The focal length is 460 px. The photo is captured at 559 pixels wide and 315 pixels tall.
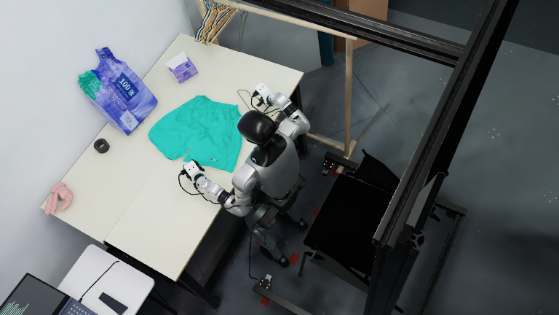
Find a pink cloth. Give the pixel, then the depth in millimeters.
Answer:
(67, 192), 2147 millimeters

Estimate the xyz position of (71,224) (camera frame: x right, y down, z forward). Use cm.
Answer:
(-94.8, 30.4, 210.7)

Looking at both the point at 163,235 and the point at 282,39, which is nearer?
the point at 163,235

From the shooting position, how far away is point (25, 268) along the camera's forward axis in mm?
2249

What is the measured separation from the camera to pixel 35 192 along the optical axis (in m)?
2.128

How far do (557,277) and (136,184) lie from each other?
88.52 inches

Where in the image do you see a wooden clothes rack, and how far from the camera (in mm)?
(351, 146), 2984 mm

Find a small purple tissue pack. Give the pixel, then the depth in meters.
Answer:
[178,67], 2.410 meters

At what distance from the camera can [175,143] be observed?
2.256m

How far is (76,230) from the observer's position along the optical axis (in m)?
2.480

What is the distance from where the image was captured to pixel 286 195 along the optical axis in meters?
2.057

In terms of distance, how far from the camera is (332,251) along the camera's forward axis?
2.232 meters

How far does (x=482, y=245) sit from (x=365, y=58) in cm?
152.5

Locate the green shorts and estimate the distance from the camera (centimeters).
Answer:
(207, 138), 223.9 centimeters

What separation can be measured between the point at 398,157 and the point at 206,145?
4.360 ft

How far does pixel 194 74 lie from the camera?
2448 mm

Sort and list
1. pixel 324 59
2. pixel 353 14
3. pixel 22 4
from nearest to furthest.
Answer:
1. pixel 353 14
2. pixel 22 4
3. pixel 324 59

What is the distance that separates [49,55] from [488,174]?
246.2 cm

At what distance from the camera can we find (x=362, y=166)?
2357 mm

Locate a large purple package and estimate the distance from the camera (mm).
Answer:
(119, 91), 2200 mm

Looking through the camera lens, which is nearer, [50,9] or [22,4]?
[22,4]

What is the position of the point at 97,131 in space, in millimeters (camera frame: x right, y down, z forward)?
(-922, -131, 2338)
